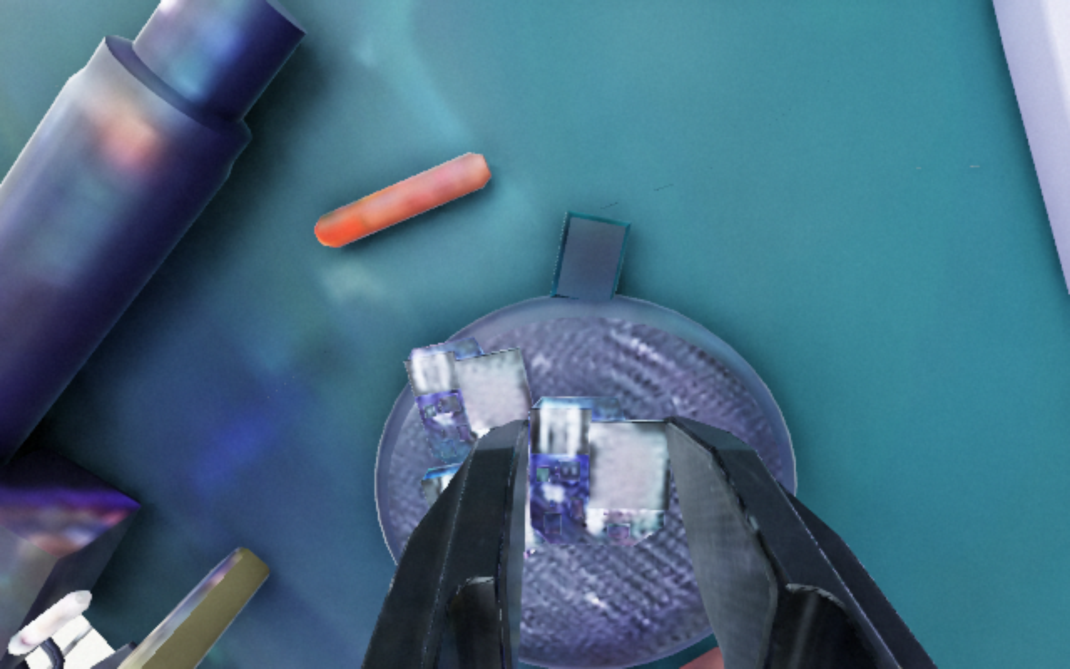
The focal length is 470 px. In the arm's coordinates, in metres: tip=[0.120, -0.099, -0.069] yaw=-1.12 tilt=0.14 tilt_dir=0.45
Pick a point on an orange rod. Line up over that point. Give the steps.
Orange rod: at (360, 221)
Going straight down, the gripper lands at: (589, 392)
Gap right in the image ≈ -0.058 m
Gap up in the image ≈ 0.045 m
Image right, in the arm's axes = (cos(yaw), sin(yaw)) = (cos(-1.12), sin(-1.12)) = (0.436, -0.900)
Image up, in the arm's axes = (-sin(yaw), cos(yaw)) = (0.900, 0.436)
Move = gap right × image right + gap up × image up = -0.058 × (0.436, -0.900) + 0.045 × (0.900, 0.436) = (0.015, 0.072) m
New position = tip + move = (0.120, -0.099) + (0.015, 0.072) = (0.135, -0.027) m
Length of the move = √(0.015² + 0.072²) = 0.074 m
Lined up before the move (within 0.02 m)? 0.074 ≥ 0.02, so no
